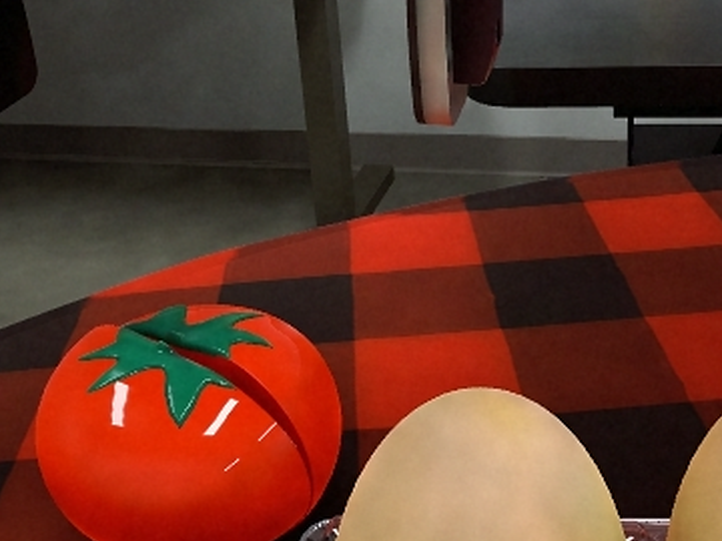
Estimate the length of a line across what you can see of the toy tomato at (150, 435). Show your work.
Physical span ~ 5.7 cm
Opposite edges: (36, 435), (340, 435)
Span in the image = 340 - 36 = 304 px
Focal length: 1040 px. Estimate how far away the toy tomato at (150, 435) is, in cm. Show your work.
Distance = focal length * physical span / span in the image = 1040 * 5.7 / 304 = 19.5 cm
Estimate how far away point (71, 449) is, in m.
0.187
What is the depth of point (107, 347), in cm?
20.1
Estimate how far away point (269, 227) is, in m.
2.154
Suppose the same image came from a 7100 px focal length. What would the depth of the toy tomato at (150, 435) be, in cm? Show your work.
Distance = focal length * physical span / span in the image = 7100 * 5.7 / 304 = 133.1 cm
